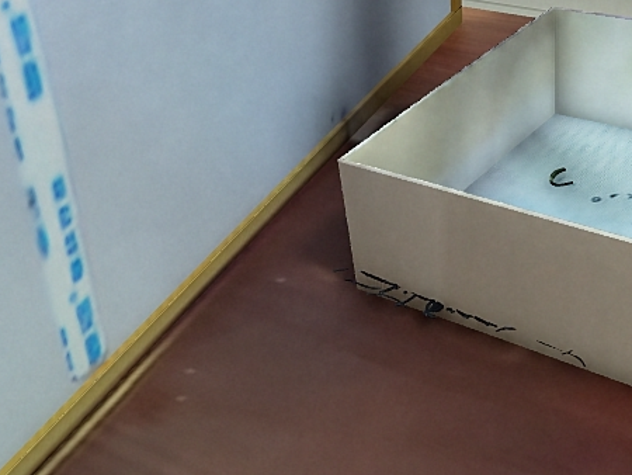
The scene depth at the spot at pixel (535,426) is 313 mm.
The camera is separated from the spot at pixel (202,61) by 374 mm.
From where the picture was taken, the spot at pixel (452,391) is about 332 mm away.
In camera coordinates, the spot at pixel (25,214) has a depth of 305 mm.
The spot at pixel (267,149) has a depth from the camera of 430 mm.
The camera is separated from the spot at pixel (198,218) by 391 mm.
From the lens, the spot at pixel (343,117) is about 489 mm away.
